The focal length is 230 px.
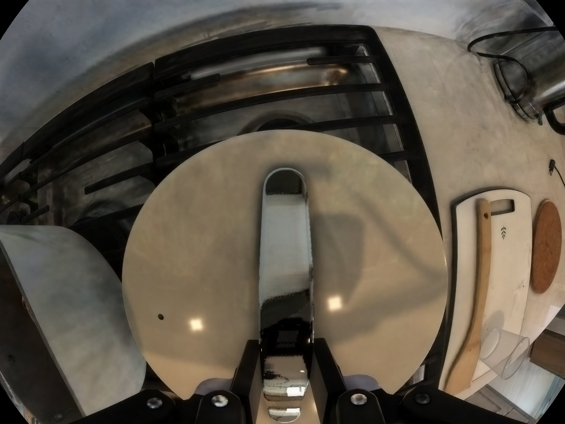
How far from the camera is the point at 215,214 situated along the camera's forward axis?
10.8 cm

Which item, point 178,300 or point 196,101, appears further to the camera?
point 196,101

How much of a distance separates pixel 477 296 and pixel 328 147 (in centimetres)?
28.3

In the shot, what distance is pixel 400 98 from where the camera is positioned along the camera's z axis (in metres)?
0.178

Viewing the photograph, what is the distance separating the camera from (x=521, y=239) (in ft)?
0.698

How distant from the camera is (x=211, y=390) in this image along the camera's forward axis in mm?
56

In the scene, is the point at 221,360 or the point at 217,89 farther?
the point at 217,89

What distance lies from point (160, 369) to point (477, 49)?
0.621 meters

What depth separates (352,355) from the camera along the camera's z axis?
0.107 metres

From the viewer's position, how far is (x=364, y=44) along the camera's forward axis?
18.3 cm

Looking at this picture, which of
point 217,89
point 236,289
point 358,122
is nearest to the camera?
point 236,289

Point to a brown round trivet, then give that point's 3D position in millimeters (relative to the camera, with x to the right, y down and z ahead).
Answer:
(536, 252), at (448, 71, 215)

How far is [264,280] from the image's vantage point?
0.284 ft

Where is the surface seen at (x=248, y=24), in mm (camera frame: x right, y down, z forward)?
(-43, -232, 214)

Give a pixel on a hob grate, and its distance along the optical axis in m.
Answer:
(418,167), 0.176 m

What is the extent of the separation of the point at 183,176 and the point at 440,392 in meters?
0.139

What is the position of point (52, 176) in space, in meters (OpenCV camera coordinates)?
(-0.275, -0.042, 0.170)

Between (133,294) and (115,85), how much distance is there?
0.221 m

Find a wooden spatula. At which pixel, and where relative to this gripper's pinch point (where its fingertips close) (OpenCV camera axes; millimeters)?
[470, 353], offset (264, 133, 108)

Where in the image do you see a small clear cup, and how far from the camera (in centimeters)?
(495, 349), 17.4 centimeters

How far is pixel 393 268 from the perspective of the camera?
107 millimetres
